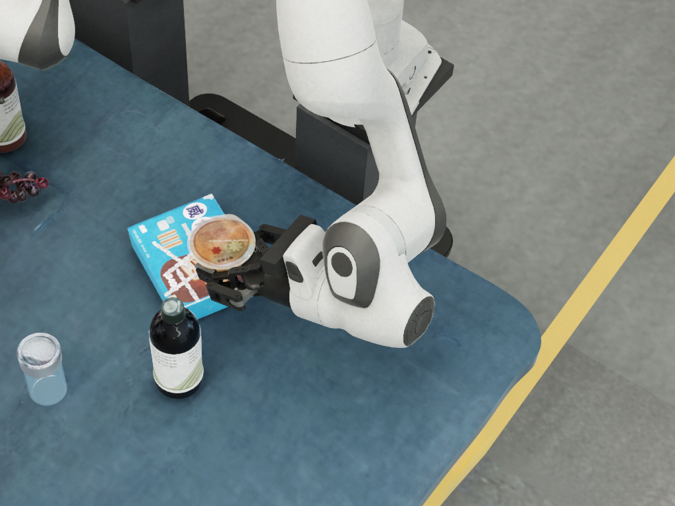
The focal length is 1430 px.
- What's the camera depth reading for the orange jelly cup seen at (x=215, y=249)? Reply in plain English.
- That's 191cm.
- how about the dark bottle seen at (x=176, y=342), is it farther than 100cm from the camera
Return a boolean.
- True
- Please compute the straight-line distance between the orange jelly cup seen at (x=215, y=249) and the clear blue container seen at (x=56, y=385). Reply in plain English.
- That's roughly 28cm.
